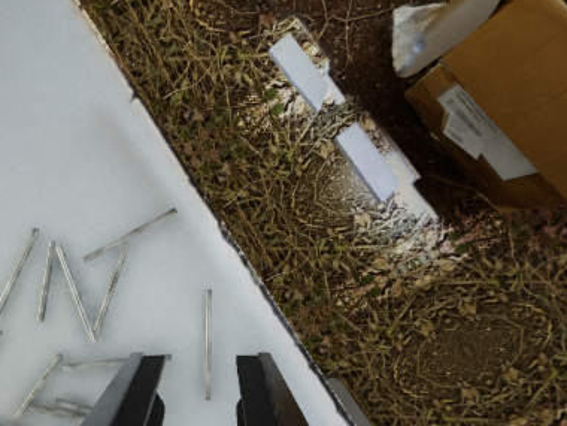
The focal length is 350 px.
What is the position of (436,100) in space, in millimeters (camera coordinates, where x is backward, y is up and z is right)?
(-821, 241, 304)

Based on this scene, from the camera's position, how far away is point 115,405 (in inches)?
3.29

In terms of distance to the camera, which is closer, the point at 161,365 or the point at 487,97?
the point at 161,365

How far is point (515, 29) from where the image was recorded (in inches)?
22.86

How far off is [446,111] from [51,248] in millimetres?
817

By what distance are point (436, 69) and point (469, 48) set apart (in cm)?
13.9

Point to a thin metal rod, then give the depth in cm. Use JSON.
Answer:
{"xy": [209, 374], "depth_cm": 14.7}

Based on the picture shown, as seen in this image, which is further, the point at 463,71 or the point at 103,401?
the point at 463,71

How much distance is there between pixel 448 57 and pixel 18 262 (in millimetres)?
715

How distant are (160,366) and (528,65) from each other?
26.70 inches

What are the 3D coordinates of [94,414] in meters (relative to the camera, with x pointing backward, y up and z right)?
(-0.079, -0.049, -0.047)

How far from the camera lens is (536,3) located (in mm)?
550

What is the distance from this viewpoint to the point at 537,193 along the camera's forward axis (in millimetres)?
755

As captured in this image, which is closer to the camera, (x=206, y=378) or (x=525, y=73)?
(x=206, y=378)

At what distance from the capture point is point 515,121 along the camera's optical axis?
648 millimetres

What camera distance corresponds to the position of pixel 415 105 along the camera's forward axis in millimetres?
882

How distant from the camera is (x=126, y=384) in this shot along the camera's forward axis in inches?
3.68

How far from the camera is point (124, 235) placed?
5.55 inches
